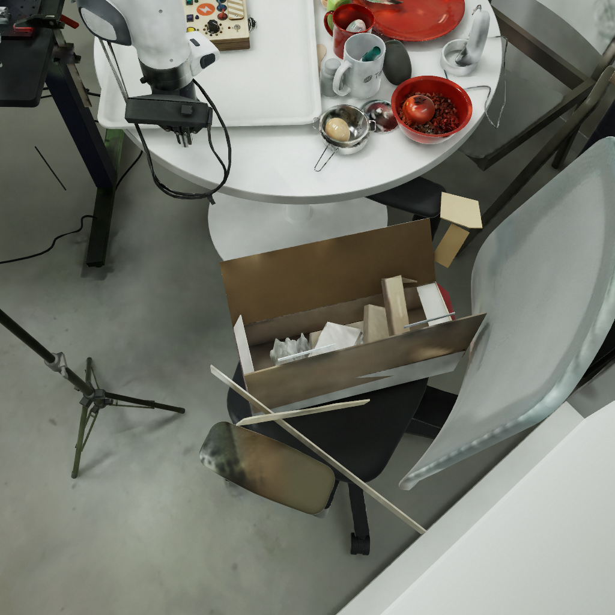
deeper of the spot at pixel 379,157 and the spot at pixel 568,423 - the spot at pixel 568,423
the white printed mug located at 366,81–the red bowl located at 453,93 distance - 0.18 m
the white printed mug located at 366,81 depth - 1.23 m
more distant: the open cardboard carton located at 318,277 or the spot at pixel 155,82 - the open cardboard carton located at 318,277
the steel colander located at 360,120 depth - 1.22 m
